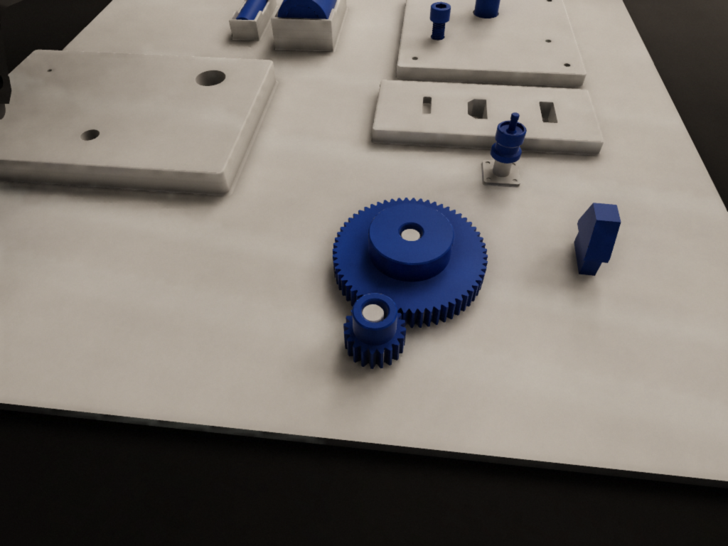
Measured in 3D, the distance from the spot at (413, 537) to the large blue disc at (435, 266) is 9 cm.
The range from the camera to the small blue cylindrical fastener at (444, 8) is 31 cm.
In camera coordinates, the large blue disc at (435, 266) has a depth of 19 cm.
The small blue gear at (370, 335) sits 17 cm from the camera.
When the small blue block at (601, 222) and the spot at (623, 172) are compared by distance to the camera, the closer is the small blue block at (601, 222).
The z-distance from the camera to the spot at (458, 175) is 25 cm.
